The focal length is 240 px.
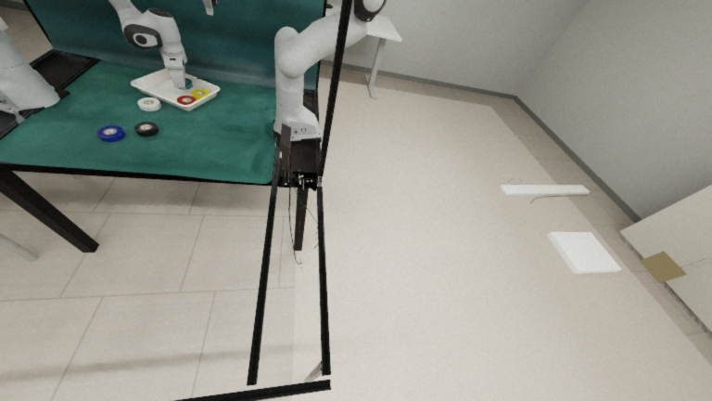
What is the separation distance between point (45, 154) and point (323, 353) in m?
1.102

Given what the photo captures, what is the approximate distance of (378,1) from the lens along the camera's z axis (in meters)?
0.740

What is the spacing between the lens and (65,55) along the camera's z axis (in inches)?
44.75

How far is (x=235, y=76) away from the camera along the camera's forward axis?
129.6 cm

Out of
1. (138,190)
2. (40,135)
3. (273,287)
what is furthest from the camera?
(138,190)

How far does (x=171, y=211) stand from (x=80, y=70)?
804 millimetres

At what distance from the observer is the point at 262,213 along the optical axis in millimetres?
1686

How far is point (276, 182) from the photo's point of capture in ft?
3.025

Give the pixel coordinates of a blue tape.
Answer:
(105, 133)

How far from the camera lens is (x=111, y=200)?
1505 mm

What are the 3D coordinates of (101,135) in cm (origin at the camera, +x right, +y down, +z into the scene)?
(-91.8, -23.3, 87.2)

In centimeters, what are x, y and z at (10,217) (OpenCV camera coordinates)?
(-188.9, 9.4, 132.2)

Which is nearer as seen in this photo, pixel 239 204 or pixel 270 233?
pixel 270 233

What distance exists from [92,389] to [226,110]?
1.299 meters

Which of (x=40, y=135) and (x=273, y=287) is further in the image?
(x=273, y=287)

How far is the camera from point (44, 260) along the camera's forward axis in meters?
1.235

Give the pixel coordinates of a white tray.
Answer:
[148,84]

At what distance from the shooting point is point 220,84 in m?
1.267

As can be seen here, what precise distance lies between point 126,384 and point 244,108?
131.5 centimetres
